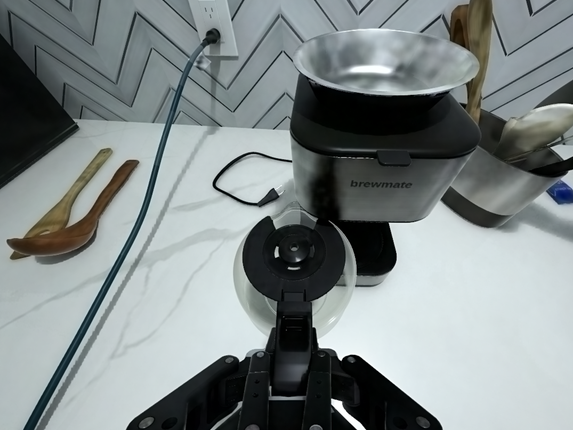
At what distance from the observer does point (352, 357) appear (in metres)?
0.143

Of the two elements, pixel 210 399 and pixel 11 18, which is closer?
pixel 210 399

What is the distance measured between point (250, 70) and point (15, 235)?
555mm

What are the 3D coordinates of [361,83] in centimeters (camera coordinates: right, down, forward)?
(7.1, -12.5, 19.7)

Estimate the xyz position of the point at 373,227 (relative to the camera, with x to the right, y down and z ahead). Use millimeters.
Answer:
(141, 18, 345)

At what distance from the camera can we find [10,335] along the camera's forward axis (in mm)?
345

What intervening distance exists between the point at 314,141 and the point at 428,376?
31.1 cm

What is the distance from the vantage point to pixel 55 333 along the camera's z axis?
0.341 meters

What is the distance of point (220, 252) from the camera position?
394mm

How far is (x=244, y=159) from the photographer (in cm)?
54.2

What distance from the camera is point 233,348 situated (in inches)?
12.13

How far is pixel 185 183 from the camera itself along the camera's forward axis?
50.5 centimetres

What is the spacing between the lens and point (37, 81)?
1.854 ft

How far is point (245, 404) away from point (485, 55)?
491 millimetres

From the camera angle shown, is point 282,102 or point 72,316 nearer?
point 72,316

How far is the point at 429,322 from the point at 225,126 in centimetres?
63.8

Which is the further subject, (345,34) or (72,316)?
(72,316)
